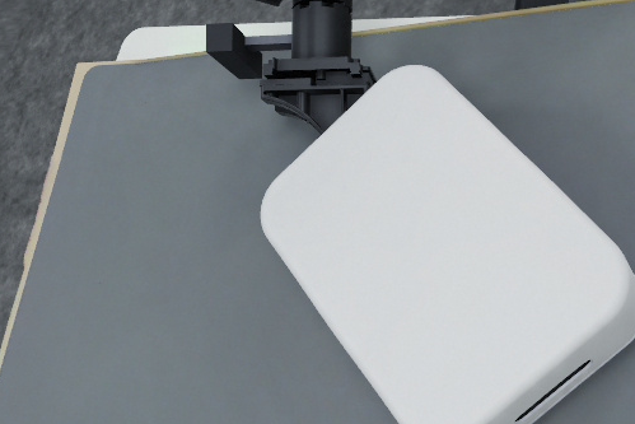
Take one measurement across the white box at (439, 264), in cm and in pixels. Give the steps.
True span ~ 19.3 cm
Endpoints: (342, 345), (546, 176)
Span in pixels = sqrt((546 - 342)**2 + (345 - 176)**2) = 265 px
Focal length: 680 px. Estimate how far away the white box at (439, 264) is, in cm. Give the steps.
Depth = focal length * true span / span in pixels = 680 * 19.3 / 265 = 49.5 cm
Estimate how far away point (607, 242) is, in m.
0.454
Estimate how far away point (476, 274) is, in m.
0.485
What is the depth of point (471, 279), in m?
0.485
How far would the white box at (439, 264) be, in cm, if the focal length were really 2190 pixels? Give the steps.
Depth = focal length * true span / span in pixels = 2190 * 19.3 / 265 = 159.5 cm
